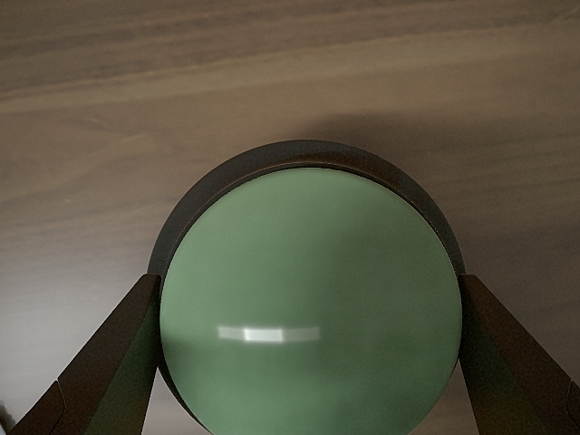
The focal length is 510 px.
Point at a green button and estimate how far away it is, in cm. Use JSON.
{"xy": [329, 297], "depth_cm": 10.7}
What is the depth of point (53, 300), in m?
0.20
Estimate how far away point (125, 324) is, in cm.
11.1
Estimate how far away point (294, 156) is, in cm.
13.6
